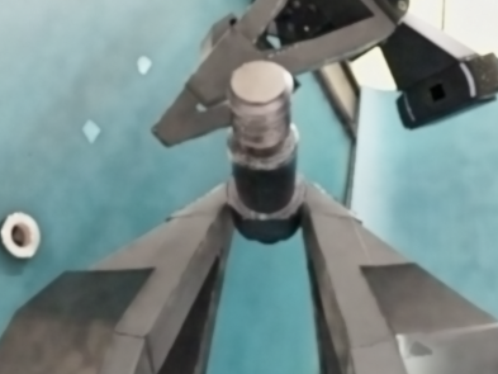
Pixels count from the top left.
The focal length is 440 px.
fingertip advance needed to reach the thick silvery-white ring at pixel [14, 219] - 55 mm
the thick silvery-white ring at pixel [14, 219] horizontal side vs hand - left
